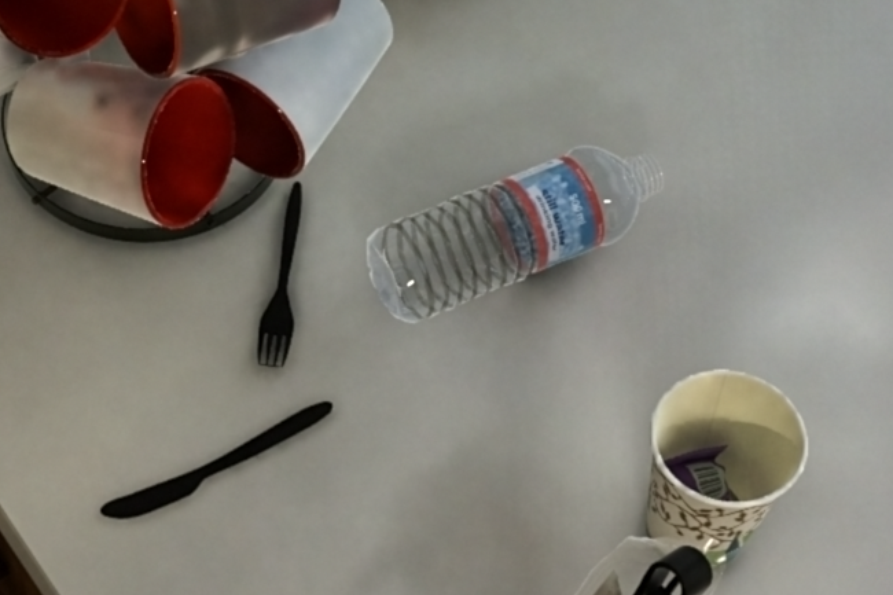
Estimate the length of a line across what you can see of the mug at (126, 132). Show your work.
Physical size ~ 13.5 cm
Edge pixels: (12, 94), (230, 167)
Size in the image = sqrt((230 - 12)**2 + (167 - 94)**2) = 230 px
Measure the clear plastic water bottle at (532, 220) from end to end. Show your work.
Physical size ~ 19.9 cm
Edge pixels: (373, 285), (660, 168)
Size in the image = sqrt((660 - 373)**2 + (285 - 168)**2) = 310 px
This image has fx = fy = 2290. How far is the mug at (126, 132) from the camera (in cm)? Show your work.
Distance from the camera = focal length * physical size / size in the image = 2290 * 13.5 / 230 = 134.4 cm
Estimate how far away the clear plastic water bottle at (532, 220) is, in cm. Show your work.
Distance from the camera = focal length * physical size / size in the image = 2290 * 19.9 / 310 = 147.0 cm
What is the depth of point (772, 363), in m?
1.44
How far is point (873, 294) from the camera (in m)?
1.47
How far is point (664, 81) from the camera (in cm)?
154.9
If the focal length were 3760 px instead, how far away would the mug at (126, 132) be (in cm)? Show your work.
Distance from the camera = focal length * physical size / size in the image = 3760 * 13.5 / 230 = 220.7 cm
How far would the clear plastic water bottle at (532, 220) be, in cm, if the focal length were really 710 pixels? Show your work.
Distance from the camera = focal length * physical size / size in the image = 710 * 19.9 / 310 = 45.6 cm
